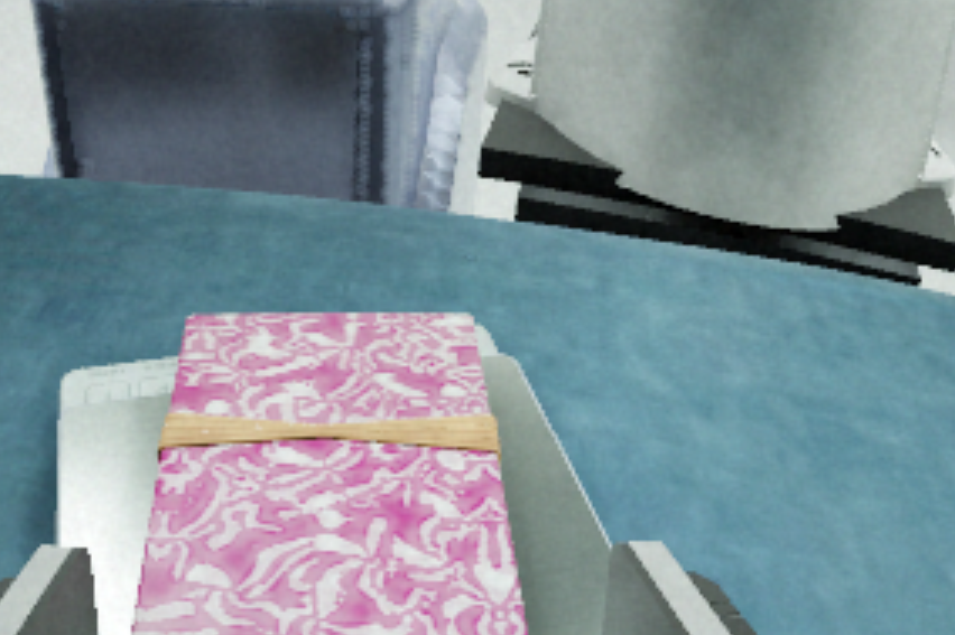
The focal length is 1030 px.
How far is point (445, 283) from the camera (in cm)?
28.8
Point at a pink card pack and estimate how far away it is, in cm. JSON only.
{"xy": [284, 579], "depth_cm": 15.6}
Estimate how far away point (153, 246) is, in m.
0.303
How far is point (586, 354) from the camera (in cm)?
26.3
